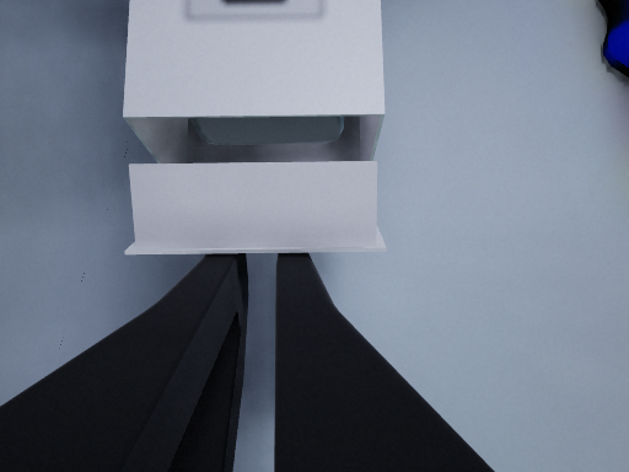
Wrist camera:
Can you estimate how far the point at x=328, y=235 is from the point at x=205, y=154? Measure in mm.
56 mm

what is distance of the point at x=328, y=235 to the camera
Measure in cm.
9.8 cm

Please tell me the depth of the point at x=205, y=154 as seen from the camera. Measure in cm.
14.3 cm

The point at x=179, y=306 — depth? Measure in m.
0.080 m

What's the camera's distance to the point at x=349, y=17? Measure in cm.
10.1 cm

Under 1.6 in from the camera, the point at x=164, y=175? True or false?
False

